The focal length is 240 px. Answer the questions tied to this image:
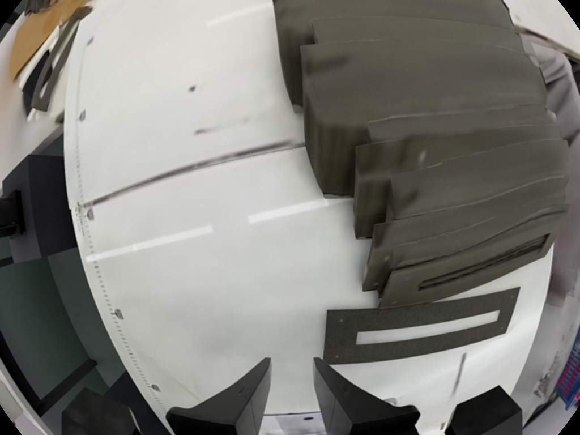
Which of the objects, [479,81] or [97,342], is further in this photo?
[97,342]

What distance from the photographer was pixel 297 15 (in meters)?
0.101

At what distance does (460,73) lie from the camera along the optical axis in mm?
99

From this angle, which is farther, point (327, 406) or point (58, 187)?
point (58, 187)

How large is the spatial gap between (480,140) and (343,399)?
0.160 m

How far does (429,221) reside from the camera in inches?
4.56

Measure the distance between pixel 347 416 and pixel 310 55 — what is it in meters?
0.159

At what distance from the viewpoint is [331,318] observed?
0.163 meters

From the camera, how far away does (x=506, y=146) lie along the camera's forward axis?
10.9 cm

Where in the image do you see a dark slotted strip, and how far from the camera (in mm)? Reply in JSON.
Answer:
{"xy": [341, 330], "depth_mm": 164}

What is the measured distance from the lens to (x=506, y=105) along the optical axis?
106mm

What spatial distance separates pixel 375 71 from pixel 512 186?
0.397ft

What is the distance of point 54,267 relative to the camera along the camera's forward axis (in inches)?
38.91

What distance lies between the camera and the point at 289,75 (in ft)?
0.410

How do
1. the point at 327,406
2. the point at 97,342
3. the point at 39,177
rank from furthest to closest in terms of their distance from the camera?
the point at 97,342, the point at 39,177, the point at 327,406

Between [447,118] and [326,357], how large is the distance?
0.189 m

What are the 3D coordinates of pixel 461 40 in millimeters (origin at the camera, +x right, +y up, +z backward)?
(114, 118, -97)

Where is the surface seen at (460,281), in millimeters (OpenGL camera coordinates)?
(129, -48, -143)
